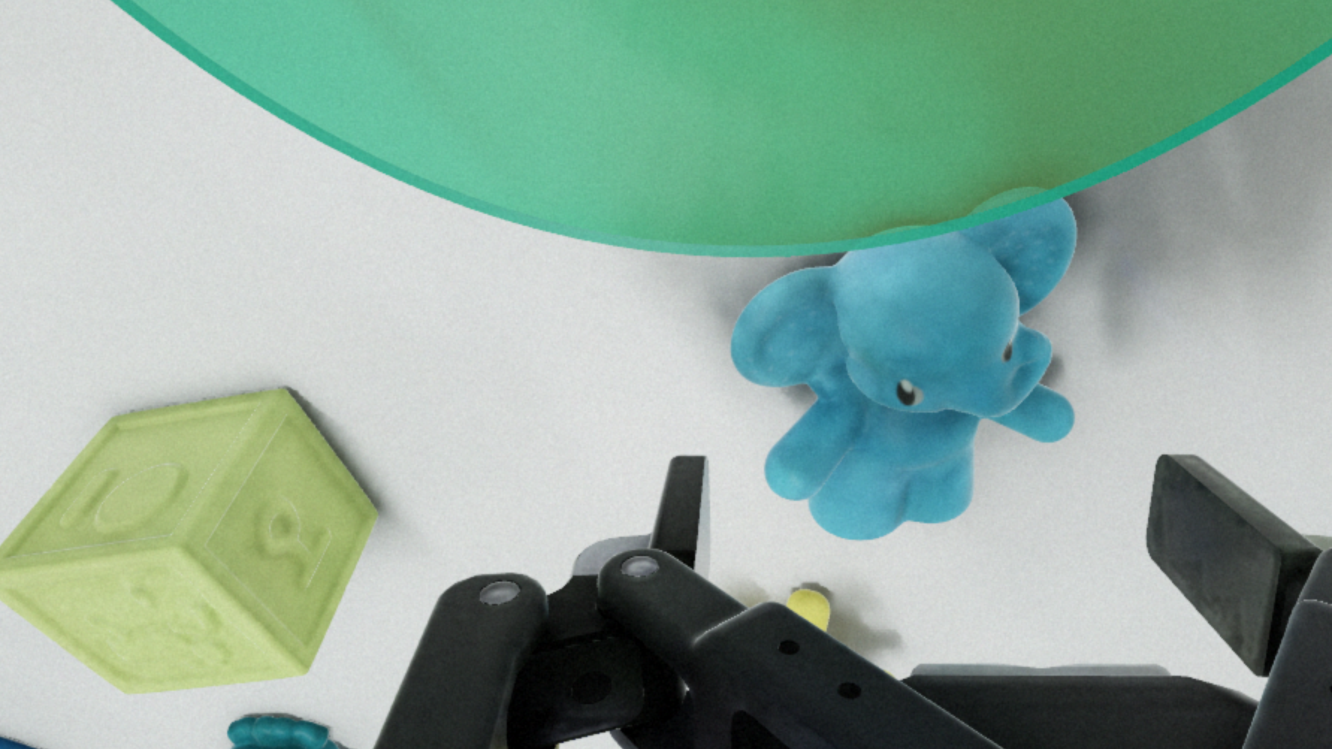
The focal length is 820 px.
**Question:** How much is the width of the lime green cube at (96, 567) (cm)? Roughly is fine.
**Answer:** 8 cm

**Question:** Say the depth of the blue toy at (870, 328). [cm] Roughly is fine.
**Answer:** 16 cm

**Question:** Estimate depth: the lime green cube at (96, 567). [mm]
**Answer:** 183 mm

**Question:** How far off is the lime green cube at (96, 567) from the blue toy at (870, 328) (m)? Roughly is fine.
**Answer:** 0.18 m

